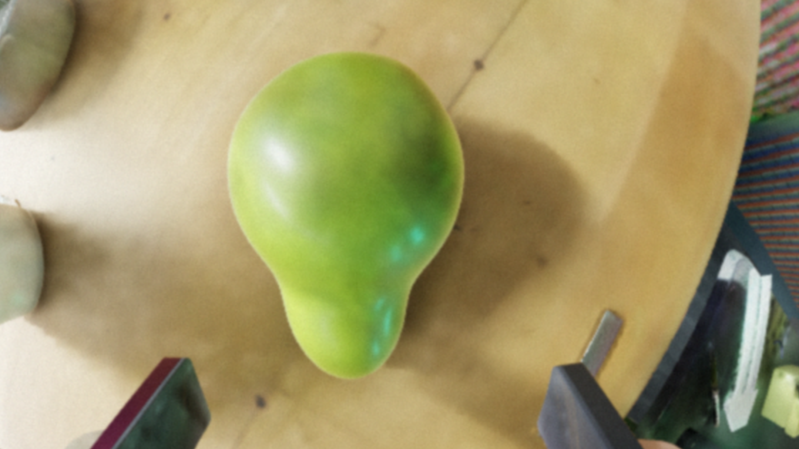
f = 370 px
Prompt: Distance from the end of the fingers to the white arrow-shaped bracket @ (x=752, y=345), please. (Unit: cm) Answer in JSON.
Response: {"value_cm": 38.5}

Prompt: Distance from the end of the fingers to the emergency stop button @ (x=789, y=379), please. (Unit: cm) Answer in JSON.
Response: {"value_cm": 44.4}

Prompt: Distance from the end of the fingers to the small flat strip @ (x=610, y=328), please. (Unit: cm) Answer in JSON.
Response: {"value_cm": 10.1}

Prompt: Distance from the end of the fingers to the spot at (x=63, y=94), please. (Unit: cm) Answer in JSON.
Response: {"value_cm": 20.7}

